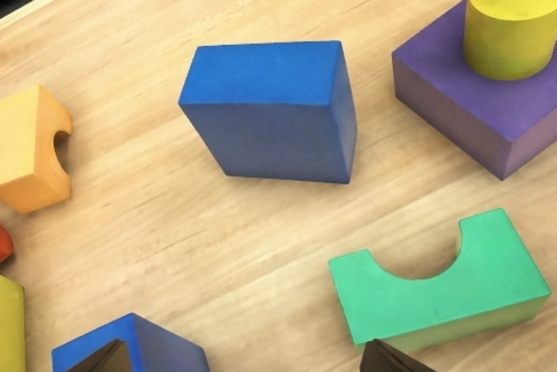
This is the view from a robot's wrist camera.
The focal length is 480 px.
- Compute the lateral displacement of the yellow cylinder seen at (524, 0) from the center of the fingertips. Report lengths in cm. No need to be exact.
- Right by 12 centimeters
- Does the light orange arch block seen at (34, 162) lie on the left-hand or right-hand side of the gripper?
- Left
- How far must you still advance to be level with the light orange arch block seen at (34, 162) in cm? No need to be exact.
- 18 centimeters
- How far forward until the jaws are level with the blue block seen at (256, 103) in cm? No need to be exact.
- 13 centimeters
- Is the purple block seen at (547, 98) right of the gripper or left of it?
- Right
